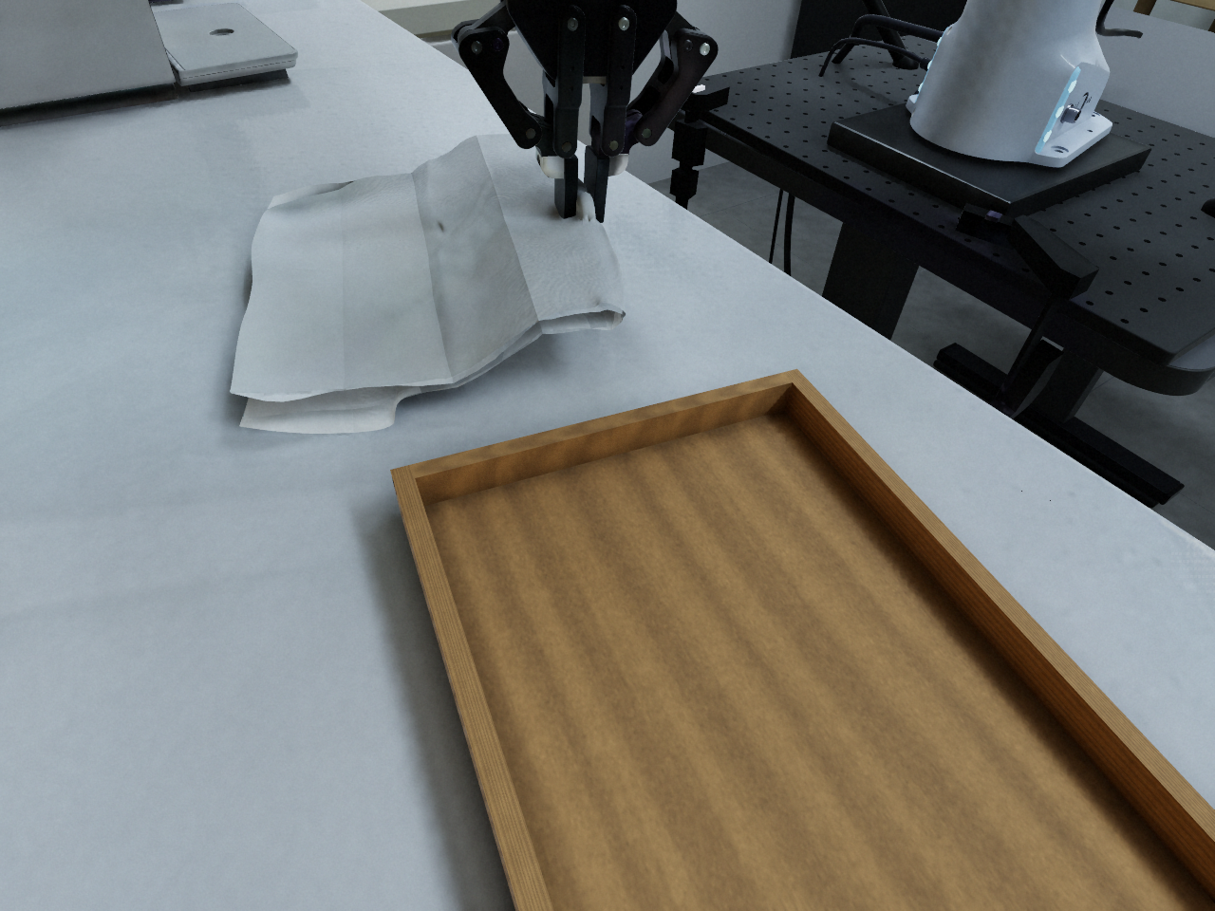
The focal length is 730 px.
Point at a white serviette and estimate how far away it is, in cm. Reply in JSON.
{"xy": [377, 274], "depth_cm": 40.7}
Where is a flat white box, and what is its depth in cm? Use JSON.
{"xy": [201, 39], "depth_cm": 65.4}
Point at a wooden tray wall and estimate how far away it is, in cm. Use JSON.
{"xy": [529, 452], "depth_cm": 30.1}
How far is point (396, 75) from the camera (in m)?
0.676
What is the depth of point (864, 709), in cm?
24.4
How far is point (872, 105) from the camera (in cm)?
90.2
